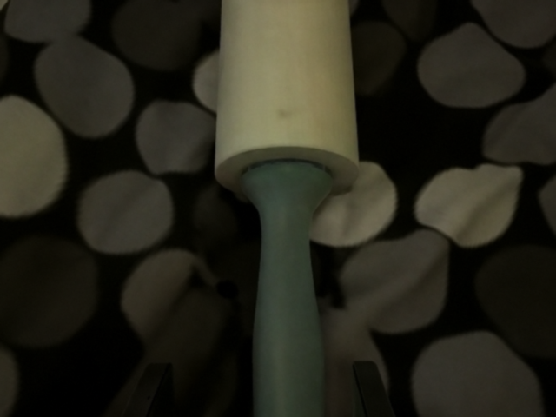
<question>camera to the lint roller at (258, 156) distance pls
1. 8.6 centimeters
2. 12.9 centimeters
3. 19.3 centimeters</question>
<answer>3</answer>
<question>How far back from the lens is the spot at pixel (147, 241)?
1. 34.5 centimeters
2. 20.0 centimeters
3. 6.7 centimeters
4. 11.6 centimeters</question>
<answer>2</answer>
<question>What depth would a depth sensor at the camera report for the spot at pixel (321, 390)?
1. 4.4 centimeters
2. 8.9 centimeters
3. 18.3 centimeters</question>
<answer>3</answer>
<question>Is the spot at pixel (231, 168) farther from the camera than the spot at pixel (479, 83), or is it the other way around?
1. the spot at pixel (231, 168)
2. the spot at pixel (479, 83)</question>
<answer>2</answer>
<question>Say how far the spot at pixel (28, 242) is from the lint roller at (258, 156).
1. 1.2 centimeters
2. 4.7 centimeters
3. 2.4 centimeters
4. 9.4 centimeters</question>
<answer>4</answer>
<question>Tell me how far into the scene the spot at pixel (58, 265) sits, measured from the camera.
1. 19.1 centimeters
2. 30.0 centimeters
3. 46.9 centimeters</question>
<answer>1</answer>
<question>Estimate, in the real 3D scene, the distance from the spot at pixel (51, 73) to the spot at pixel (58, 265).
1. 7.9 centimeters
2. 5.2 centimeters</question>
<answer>1</answer>
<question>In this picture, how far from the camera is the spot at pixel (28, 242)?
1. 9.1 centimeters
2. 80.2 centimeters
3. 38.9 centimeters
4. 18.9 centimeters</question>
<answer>4</answer>
